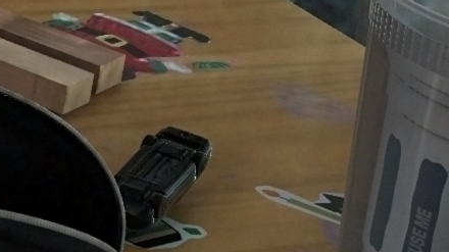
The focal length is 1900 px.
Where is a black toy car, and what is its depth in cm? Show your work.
Pixel: (147, 194)
Edges: (132, 155), (183, 196)
Apparent size = sqrt((183 - 132)^2 + (196 - 155)^2) = 65 px
Physical size ≈ 2.7 cm
Depth = focal length * physical size / apparent size = 1900 * 2.7 / 65 = 78.9 cm
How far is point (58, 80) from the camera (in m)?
0.87
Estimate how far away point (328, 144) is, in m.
0.89
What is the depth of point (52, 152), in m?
0.69
